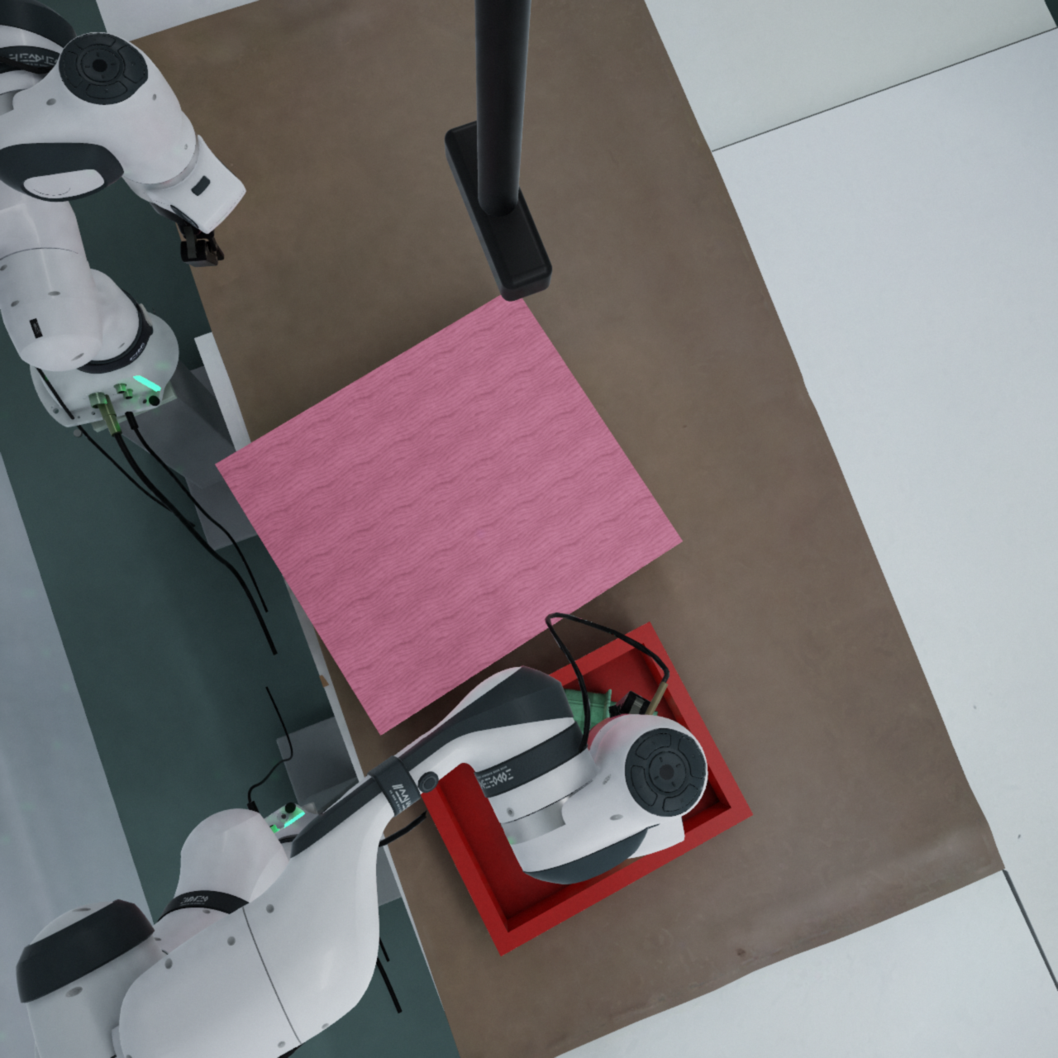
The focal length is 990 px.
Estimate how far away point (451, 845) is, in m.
1.301
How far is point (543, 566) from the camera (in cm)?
133.6
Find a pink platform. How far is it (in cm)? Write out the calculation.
Pixel: (402, 506)
Edge pixels: (297, 600), (599, 414)
Span in the image = sqrt((599 - 297)**2 + (600 - 414)**2) = 355 px
Physical span ~ 48.2 cm
Distance = focal length * physical span / span in the image = 990 * 48.2 / 355 = 134.4 cm
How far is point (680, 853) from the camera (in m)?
1.312
